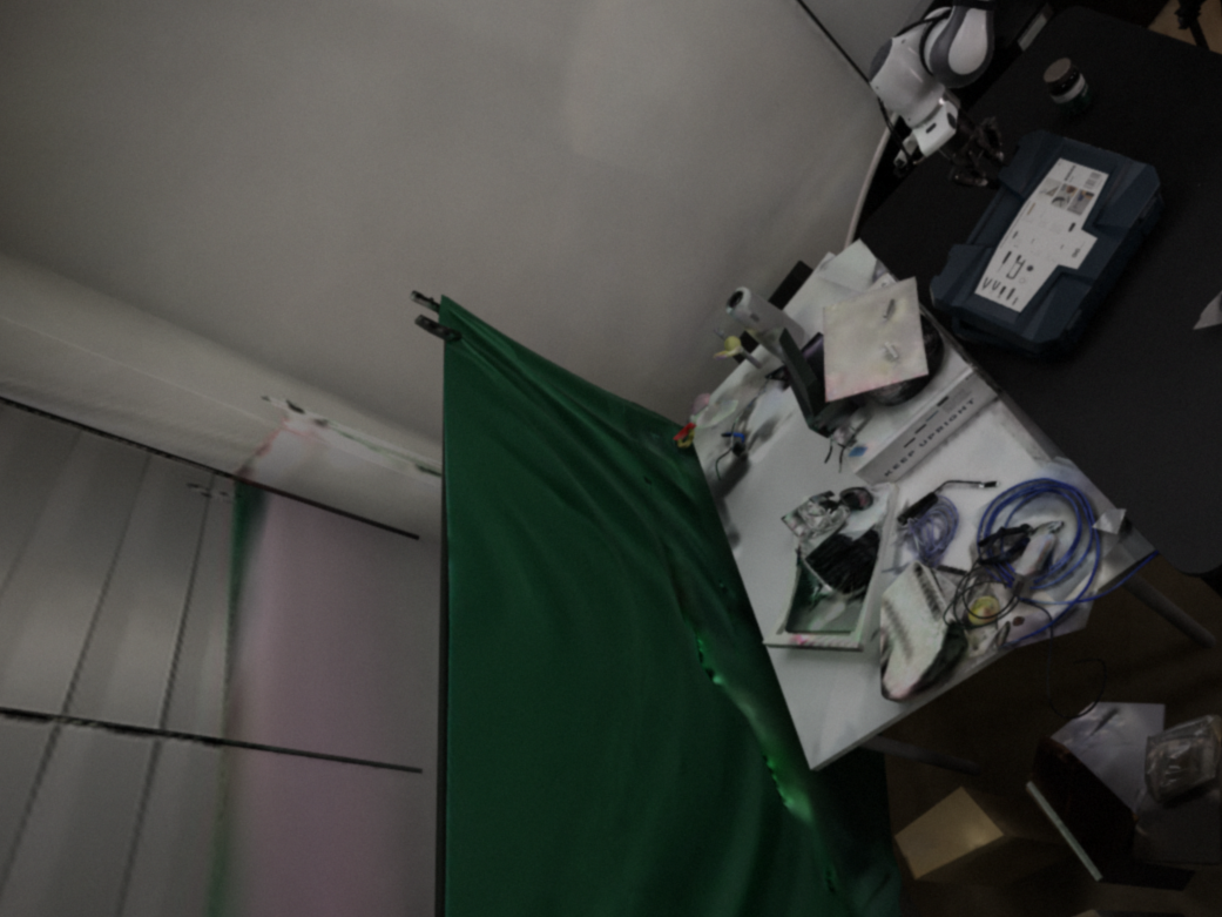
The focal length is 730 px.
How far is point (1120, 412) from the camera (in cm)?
132.4
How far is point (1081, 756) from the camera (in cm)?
140.6
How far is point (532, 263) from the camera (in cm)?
249.3
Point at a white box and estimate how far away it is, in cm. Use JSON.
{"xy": [880, 430], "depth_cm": 161.1}
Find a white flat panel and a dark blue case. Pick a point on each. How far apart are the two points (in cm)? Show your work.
White flat panel: at (871, 358), depth: about 157.1 cm
Dark blue case: at (1055, 245), depth: about 138.6 cm
Gap across the image: about 34.7 cm
Depth gap = 157.1 - 138.6 = 18.5 cm
Total distance = sqrt(gap across the image^2 + depth gap^2) = sqrt(34.7^2 + 18.5^2) = 39.3 cm
